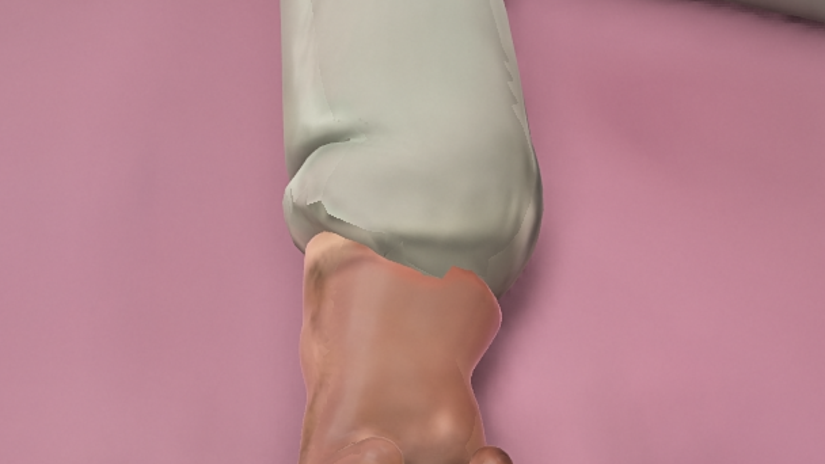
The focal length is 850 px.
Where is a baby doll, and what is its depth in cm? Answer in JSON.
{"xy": [379, 64], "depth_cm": 15.4}
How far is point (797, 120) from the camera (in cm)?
21.3
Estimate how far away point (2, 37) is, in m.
0.226
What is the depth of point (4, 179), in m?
0.204
